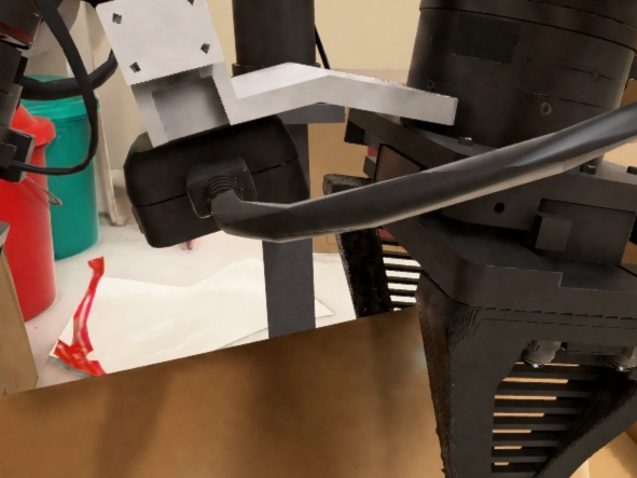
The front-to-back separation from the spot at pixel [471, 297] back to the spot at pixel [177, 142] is 4.0 cm.
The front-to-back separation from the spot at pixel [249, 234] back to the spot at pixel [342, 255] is 12.4 cm.
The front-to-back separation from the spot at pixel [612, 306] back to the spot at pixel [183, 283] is 93.6 cm.
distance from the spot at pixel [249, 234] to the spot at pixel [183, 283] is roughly 97.3 cm
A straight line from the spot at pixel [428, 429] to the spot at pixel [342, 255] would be 6.8 cm long.
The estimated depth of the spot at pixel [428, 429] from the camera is 21.0 cm.
